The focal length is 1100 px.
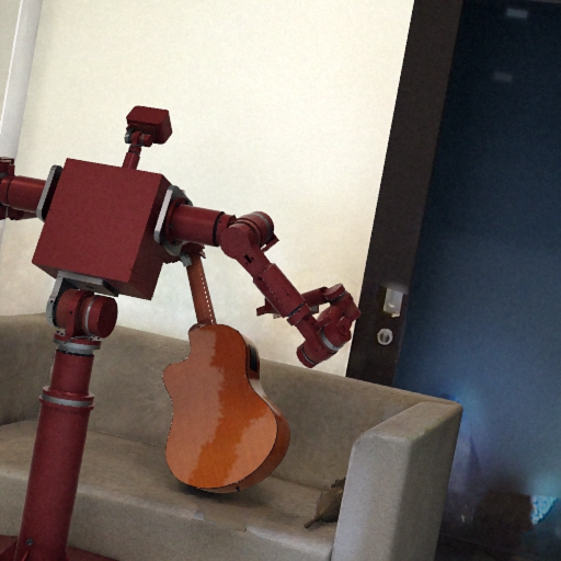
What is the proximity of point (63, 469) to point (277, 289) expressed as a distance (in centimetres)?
72.9

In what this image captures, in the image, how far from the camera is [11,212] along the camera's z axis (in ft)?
10.22

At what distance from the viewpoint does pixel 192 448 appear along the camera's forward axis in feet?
10.61

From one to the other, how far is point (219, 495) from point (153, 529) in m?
0.25

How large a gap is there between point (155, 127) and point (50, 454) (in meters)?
0.91

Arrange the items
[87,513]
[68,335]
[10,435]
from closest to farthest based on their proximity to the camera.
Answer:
1. [68,335]
2. [87,513]
3. [10,435]

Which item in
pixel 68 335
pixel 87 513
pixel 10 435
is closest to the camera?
pixel 68 335

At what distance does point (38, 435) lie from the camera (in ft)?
9.33

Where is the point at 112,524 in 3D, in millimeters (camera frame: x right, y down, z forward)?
(-479, 694, 3139)

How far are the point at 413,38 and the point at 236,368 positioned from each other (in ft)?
4.29

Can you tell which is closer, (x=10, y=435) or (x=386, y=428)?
(x=386, y=428)

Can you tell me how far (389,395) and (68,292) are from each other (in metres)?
1.22

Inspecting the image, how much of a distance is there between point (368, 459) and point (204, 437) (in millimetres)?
559

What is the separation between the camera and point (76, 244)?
9.327 feet

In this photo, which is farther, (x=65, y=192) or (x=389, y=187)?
(x=389, y=187)

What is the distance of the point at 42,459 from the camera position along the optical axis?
9.289ft

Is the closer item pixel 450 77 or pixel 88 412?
pixel 88 412

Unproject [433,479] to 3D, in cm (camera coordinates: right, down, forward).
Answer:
(45.8, 59.6, 330.4)

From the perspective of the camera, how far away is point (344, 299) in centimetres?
299.5

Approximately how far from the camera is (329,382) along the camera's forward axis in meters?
3.66

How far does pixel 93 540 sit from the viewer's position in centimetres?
315.8

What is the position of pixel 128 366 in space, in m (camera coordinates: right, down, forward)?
(-0.531, 0.301, 3.860)

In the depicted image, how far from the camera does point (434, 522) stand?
3491 mm
